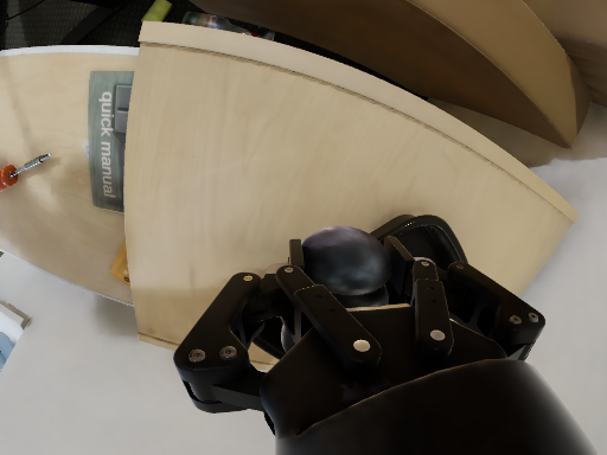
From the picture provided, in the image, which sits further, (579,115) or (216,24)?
(216,24)

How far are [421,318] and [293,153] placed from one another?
160 millimetres

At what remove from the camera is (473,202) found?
0.774ft

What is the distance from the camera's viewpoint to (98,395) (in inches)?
11.22

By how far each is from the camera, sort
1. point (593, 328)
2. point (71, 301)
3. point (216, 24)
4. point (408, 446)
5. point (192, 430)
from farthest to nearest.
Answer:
point (216, 24) > point (71, 301) > point (192, 430) > point (593, 328) > point (408, 446)

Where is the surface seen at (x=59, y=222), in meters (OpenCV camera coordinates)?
(-0.327, -0.007, 0.261)

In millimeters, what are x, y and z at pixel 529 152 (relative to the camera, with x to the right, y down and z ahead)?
(413, -138, 363)

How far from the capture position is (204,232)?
0.787ft

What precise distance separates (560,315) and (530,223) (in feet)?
0.504

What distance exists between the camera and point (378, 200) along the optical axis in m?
0.231

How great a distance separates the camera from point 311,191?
22.4cm

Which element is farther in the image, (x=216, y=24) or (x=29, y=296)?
(x=216, y=24)

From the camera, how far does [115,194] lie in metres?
0.248

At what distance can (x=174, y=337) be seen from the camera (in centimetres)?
32.6

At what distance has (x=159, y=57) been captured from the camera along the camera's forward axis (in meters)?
0.157

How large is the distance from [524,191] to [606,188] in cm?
18.3

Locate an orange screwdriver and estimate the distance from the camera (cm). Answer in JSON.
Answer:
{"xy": [8, 172], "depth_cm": 19.9}

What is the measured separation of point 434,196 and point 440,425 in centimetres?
23.3
